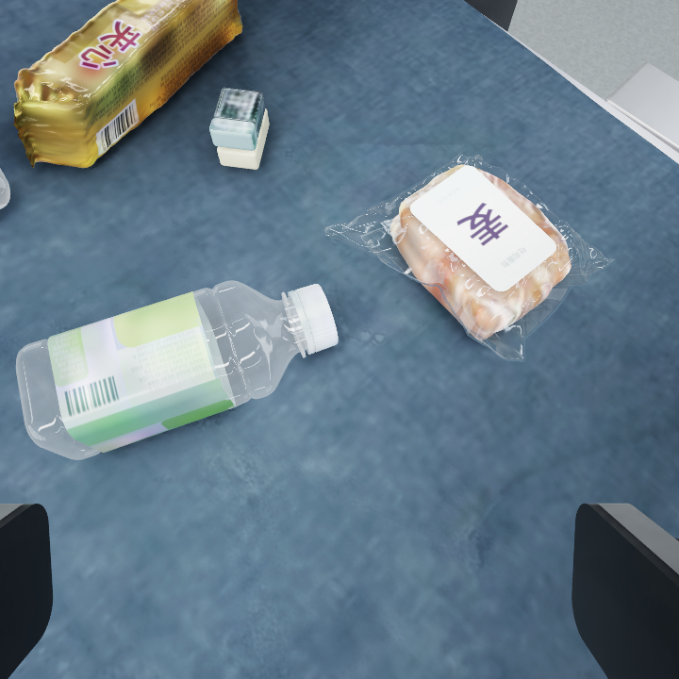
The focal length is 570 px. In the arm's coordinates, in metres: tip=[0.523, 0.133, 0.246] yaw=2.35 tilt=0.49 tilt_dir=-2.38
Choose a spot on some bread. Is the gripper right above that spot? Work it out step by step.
Bread: pixel (508, 282)
Spot straight below the gripper: (328, 557)
Offset right in the image: about 0.095 m
Offset up in the image: about 0.136 m
Image right, in the arm's axes = (cos(yaw), sin(yaw)) = (cos(2.35), sin(2.35)) = (-0.703, 0.711)
Image up, in the arm's axes = (-sin(yaw), cos(yaw)) = (-0.711, -0.703)
Move = offset right * image right + offset up * image up = 0.095 * (-0.703, 0.711) + 0.136 * (-0.711, -0.703) = (-0.163, -0.028) m
Goal = tip + move = (0.523, 0.133) + (-0.163, -0.028) = (0.360, 0.105) m
Distance to move = sqrt((-0.163)^2 + (-0.028)^2) = 0.165 m
Lined up (within 0.02 m)? 0.165 >= 0.02, so no
